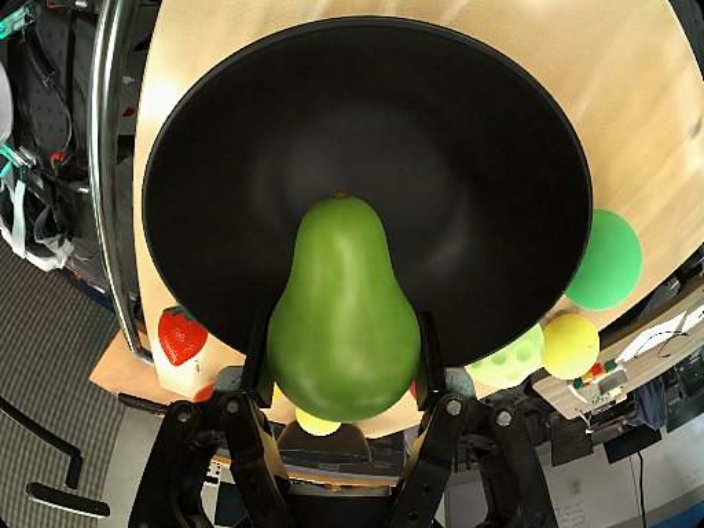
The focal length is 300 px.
closer: the green pear at (354,321) or the yellow ball at (576,337) - The green pear.
distance camera to the point at (425,381) - 0.099m.
camera range gap the point at (216,365) over the point at (114,245) - 0.100m.
